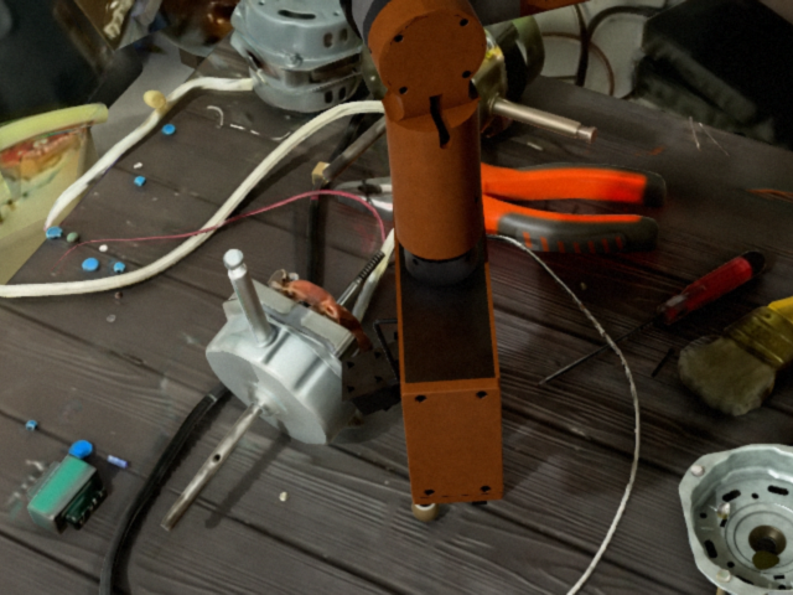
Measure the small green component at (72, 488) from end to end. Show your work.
True size ≈ 4.5 cm
Edge pixels: (39, 525), (93, 466)
Apparent size = √((93 - 39)² + (525 - 466)²) = 80 px
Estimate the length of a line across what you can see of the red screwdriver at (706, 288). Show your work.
True size ≈ 11.1 cm
Edge pixels: (614, 343), (764, 255)
Apparent size = √((764 - 614)² + (343 - 255)²) = 174 px
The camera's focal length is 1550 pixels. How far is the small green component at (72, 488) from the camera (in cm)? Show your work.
Depth = focal length × true size / apparent size = 1550 × 4.5 / 80 = 87.2 cm
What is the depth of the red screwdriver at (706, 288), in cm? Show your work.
Depth = focal length × true size / apparent size = 1550 × 11.1 / 174 = 98.9 cm
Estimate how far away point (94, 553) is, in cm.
86.0
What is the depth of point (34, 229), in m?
1.514
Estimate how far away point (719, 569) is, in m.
0.787
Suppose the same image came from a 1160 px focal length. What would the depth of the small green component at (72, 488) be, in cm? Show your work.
Depth = focal length × true size / apparent size = 1160 × 4.5 / 80 = 65.2 cm
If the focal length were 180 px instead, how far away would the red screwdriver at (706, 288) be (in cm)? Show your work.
Depth = focal length × true size / apparent size = 180 × 11.1 / 174 = 11.5 cm
